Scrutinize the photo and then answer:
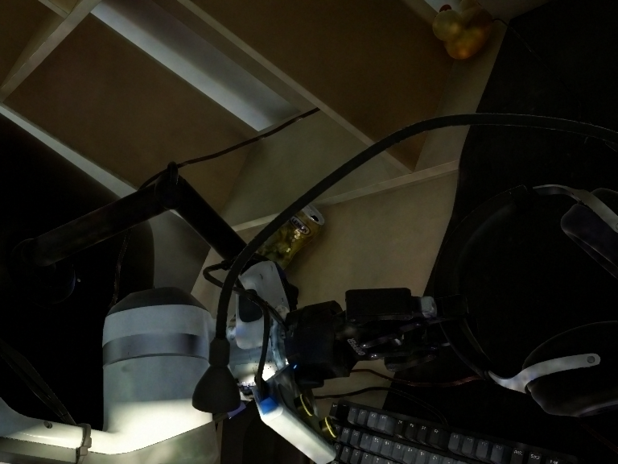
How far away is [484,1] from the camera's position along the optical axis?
3.678ft

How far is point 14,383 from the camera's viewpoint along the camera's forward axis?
3.437 ft

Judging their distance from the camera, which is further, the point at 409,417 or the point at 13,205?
the point at 13,205

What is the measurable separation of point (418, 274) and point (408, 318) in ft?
1.030

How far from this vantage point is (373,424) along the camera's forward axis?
2.895ft

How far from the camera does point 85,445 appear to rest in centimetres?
64.8

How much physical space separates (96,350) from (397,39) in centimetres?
61.6

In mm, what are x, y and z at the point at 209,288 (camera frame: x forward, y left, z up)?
(1526, 186, -106)

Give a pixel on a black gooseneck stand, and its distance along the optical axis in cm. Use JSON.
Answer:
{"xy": [212, 394], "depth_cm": 53.6}

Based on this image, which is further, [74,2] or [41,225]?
[41,225]

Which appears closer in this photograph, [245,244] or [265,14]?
[265,14]

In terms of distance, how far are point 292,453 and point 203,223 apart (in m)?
0.340

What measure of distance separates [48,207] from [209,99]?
0.512 m

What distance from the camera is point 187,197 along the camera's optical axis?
1.123 m

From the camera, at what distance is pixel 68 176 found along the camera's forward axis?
4.451ft

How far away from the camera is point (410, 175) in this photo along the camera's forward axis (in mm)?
1142

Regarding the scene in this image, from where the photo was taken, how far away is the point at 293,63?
3.421ft

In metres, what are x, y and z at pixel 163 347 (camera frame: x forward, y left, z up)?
(0.711, 0.127, -0.101)

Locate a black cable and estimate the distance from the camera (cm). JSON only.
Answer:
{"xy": [196, 159], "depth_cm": 113.3}
